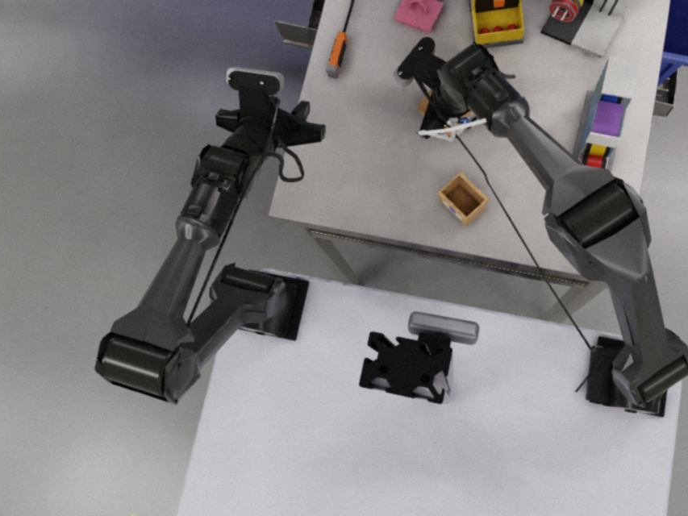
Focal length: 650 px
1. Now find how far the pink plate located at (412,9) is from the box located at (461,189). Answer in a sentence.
I'd say 0.347 meters.
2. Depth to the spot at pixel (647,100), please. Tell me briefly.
1.058 meters or so.
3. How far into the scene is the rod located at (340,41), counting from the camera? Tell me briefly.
Depth: 1.146 meters.
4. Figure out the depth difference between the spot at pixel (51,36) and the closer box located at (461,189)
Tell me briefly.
Close to 1.188 meters.
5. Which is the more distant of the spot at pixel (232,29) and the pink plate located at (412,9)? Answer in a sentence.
The more distant is the spot at pixel (232,29).
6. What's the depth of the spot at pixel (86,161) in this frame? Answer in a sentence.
It's about 2.131 meters away.
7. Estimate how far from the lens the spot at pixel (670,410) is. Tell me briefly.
Somewhere near 0.993 meters.
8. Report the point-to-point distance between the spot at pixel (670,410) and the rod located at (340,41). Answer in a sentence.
I get 0.821 meters.
